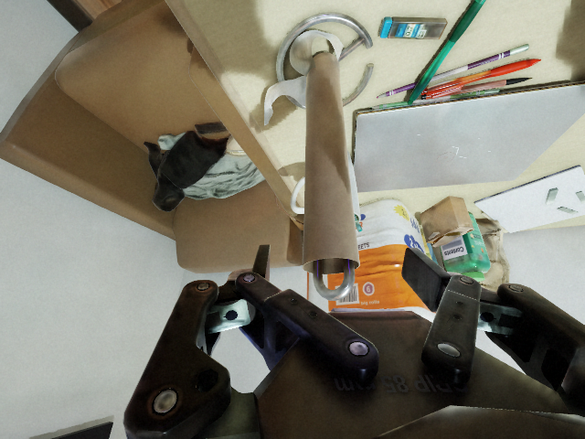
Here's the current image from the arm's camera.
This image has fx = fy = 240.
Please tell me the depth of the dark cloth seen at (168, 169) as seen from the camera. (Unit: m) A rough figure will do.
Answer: About 0.89 m from the camera.
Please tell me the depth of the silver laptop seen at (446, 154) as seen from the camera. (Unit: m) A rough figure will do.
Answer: About 0.46 m from the camera.
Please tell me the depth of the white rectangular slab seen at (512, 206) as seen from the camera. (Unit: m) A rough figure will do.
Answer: About 0.64 m from the camera.
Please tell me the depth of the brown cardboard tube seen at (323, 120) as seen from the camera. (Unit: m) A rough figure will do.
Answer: About 0.26 m from the camera.
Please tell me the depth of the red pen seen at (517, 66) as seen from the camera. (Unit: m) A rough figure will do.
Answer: About 0.32 m from the camera.
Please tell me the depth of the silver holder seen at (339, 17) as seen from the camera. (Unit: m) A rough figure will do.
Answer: About 0.28 m from the camera.
